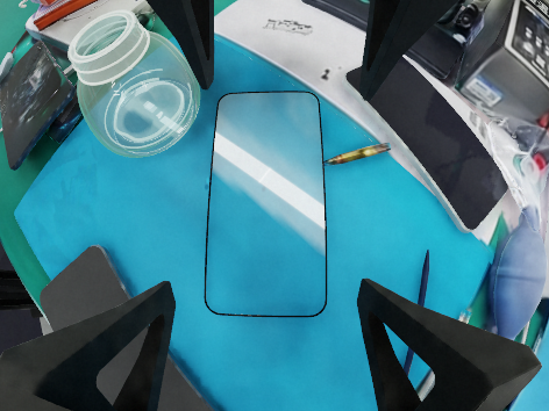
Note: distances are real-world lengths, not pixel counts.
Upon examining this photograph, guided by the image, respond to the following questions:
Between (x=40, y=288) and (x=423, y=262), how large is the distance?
0.278 meters

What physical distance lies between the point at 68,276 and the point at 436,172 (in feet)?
0.854

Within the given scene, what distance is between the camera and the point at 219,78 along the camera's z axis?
0.192 m

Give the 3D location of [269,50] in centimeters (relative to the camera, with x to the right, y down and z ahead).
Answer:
(-0.4, -12.6, 20.1)

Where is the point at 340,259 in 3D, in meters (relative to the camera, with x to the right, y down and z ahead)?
(0.040, 0.032, 0.162)

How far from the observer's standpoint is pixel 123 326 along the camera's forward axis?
68mm

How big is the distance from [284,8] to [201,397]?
316 millimetres

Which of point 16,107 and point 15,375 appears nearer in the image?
point 15,375

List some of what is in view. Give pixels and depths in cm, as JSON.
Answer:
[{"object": "grey soldering station box", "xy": [520, 57], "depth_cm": 12.7}, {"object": "black phone", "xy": [443, 156], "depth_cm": 17.3}, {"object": "screen protector", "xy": [268, 276], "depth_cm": 15.4}, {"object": "white flat slab", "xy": [311, 62], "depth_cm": 19.9}, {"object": "clear jar", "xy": [143, 96], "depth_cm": 12.6}]

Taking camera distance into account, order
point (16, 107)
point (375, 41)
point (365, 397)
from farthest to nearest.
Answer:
point (16, 107) → point (365, 397) → point (375, 41)

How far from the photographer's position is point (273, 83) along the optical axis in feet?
0.629

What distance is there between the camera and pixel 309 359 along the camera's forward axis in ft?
0.480

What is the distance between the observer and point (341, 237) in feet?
0.541

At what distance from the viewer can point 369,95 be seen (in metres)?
0.126

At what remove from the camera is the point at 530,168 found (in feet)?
0.600

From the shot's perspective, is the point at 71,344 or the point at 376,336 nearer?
the point at 71,344

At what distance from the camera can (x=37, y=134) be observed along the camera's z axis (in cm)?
15.5

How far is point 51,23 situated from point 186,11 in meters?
0.272
